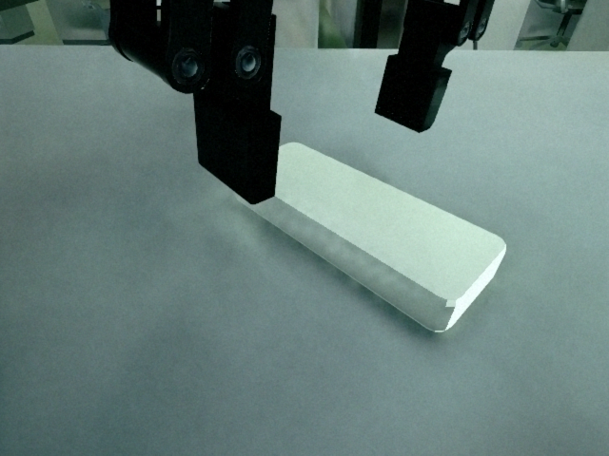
Operator: is the camera less than 43 mm away from the white eraser near (345,226)
Answer yes or no.
Robot: No.
Operator: is the camera less than 50 mm away from point (369,237)
Answer yes or no.
Robot: No.
Operator: is the camera less than 50 mm away from point (386,83)
Answer yes or no.
Robot: No.
Operator: is the camera less than 200 mm away from point (313,165)
Answer yes or no.
Robot: Yes.
Operator: is the camera less than 200 mm away from point (264,198)
Answer yes or no.
Robot: Yes.
Operator: is the camera less than 300 mm away from point (387,80)
Answer yes or no.
Robot: Yes.
